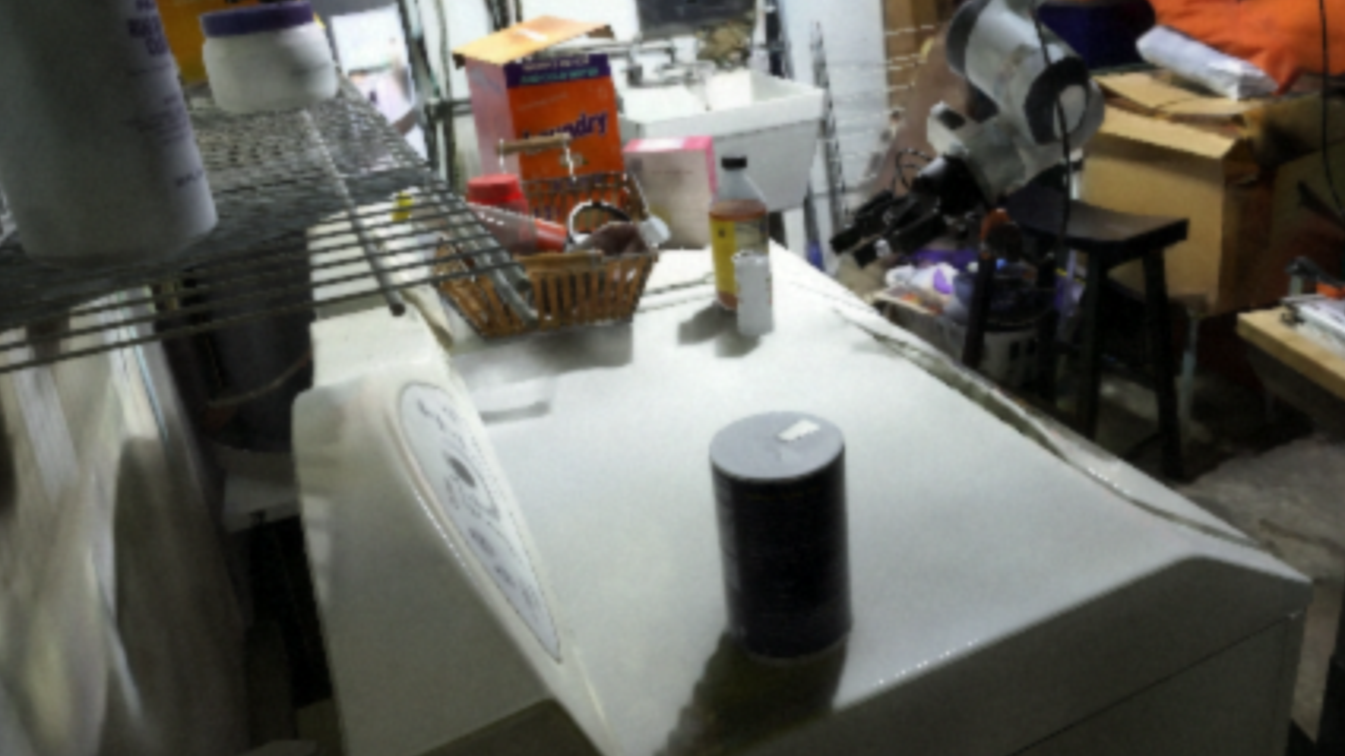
### The dark blue salt canister: how wide in mm?
About 81 mm.

### The white jar near (295, 55): how wide in mm?
About 65 mm.

### how big is the dark blue salt canister lengthwise
(Unit: mm)
About 160 mm.

### How far is the black wooden stool near (1115, 248) from me, looking through this camera in mm?
About 2048 mm.

### How far is the wicker basket near (466, 311) from where the picture was taken in mm?
About 1124 mm.

